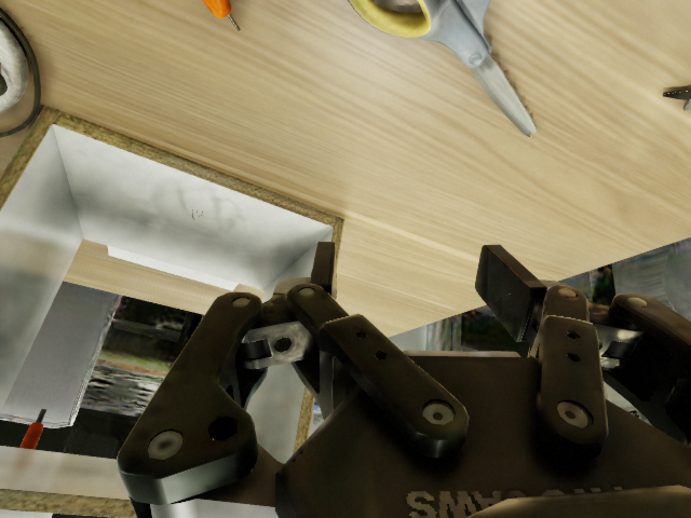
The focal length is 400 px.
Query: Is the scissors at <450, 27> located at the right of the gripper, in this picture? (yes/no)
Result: yes
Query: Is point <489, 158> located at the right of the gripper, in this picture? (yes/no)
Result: yes
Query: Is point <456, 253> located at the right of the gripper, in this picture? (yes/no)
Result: yes
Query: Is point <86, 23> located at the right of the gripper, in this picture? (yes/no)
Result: no
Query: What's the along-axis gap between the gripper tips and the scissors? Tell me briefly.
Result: Approx. 119 mm.
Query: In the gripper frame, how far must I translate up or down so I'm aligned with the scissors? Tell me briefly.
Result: Nudge it 91 mm up.
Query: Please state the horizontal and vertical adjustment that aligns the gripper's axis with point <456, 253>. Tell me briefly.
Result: Move 129 mm right and 151 mm down.
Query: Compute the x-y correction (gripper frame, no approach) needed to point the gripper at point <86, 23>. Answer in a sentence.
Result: It's 203 mm left and 97 mm up in the gripper's frame.
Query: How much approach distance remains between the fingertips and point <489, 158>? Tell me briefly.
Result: Roughly 195 mm.
